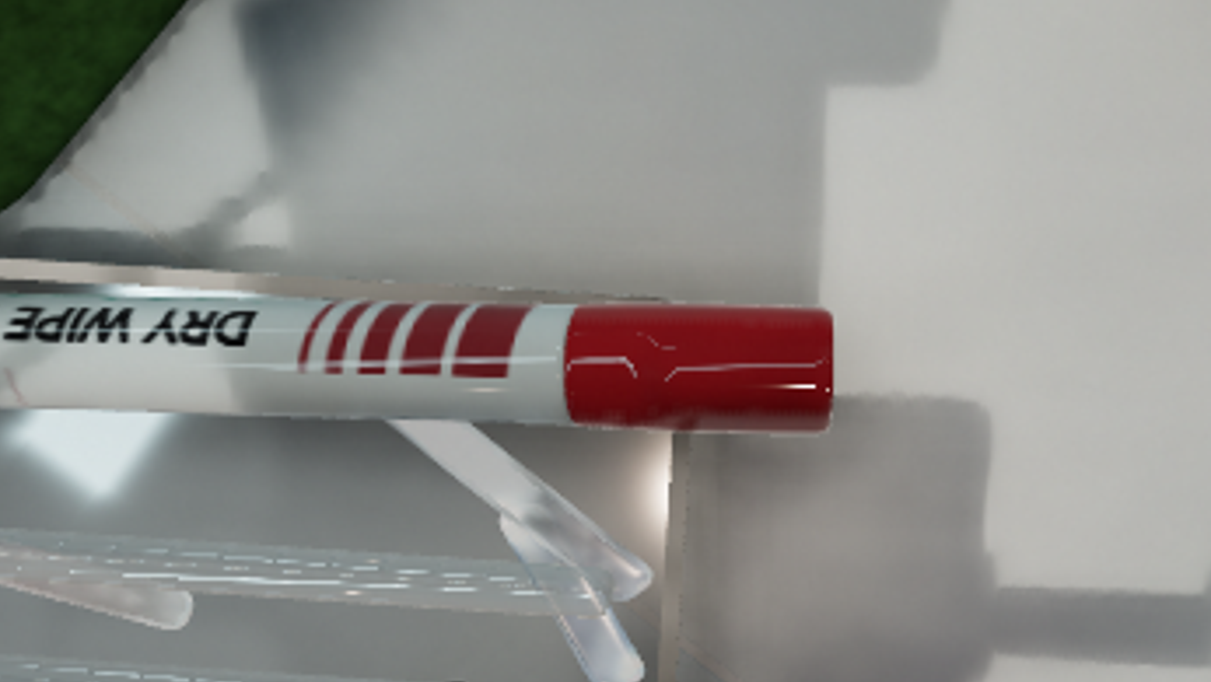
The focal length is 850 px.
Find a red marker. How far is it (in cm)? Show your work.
Position in the image: (785, 382)
Endpoints: (282, 415), (284, 297)
Size in the image = √((284 - 282)² + (415 - 297)²) = 118 px
Physical size ≈ 1.4 cm
Depth = focal length · physical size / size in the image = 850 · 1.4 / 118 = 10.1 cm
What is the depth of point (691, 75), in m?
0.119
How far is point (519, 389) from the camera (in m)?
0.098
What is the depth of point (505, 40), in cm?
11.9
